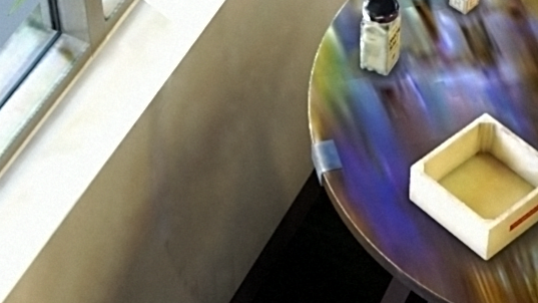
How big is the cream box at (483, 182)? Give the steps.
True size ~ 14.8 cm
Opposite edges: (439, 146), (534, 223)
Size in pixels = sqrt((534 - 439)**2 + (223 - 146)**2) = 122 px
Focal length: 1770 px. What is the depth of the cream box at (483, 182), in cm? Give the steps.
Distance from the camera = focal length * true size / size in pixels = 1770 * 14.8 / 122 = 214.7 cm
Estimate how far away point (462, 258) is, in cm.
213.1
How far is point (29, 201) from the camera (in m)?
2.48
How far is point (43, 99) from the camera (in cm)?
256.1
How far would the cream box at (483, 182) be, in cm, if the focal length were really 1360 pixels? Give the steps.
Distance from the camera = focal length * true size / size in pixels = 1360 * 14.8 / 122 = 165.0 cm
